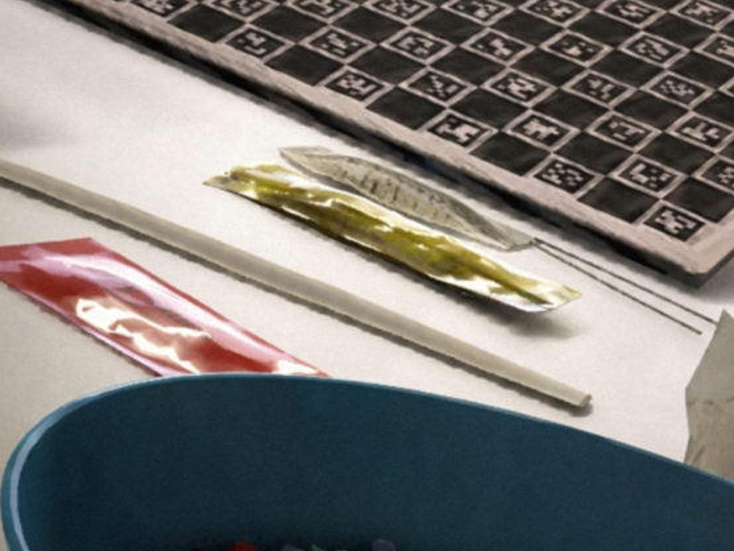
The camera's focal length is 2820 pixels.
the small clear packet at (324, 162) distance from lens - 33.8 in
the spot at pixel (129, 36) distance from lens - 37.2 in
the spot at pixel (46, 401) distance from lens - 23.5 in
